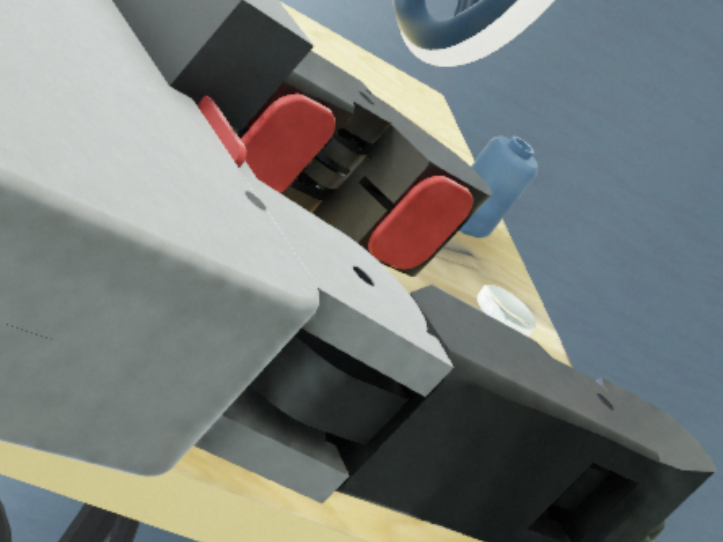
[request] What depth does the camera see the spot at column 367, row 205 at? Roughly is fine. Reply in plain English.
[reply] I'd say 0.46m.
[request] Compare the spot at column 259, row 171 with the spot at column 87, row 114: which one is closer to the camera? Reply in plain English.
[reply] The spot at column 87, row 114 is nearer.
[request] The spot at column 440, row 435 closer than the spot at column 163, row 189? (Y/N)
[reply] N
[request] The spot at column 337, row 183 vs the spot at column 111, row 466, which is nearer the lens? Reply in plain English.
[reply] Looks like the spot at column 111, row 466.
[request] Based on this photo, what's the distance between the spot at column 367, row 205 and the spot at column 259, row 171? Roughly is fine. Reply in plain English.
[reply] Approximately 0.05m.
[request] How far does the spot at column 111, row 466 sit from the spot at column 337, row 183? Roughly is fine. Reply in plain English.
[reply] About 0.21m, straight-line.
